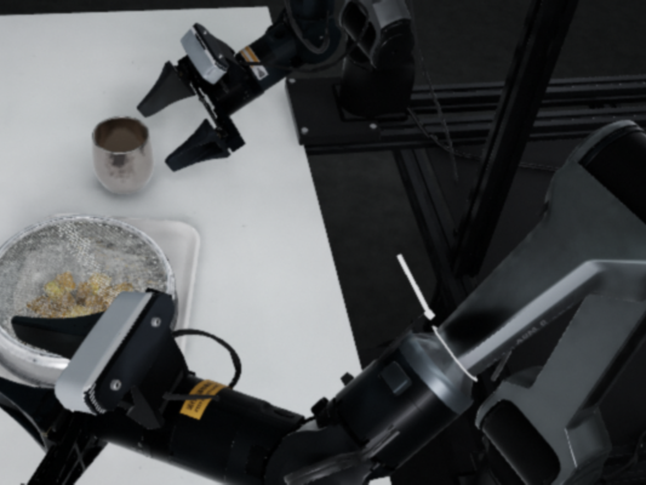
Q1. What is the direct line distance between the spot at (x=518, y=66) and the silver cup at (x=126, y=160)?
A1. 46.0 cm or so.

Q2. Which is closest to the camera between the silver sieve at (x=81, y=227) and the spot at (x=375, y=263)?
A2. Should be the silver sieve at (x=81, y=227).

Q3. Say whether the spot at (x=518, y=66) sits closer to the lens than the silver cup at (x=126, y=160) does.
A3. yes

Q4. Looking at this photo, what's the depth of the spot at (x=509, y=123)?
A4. 86.5 cm, roughly.

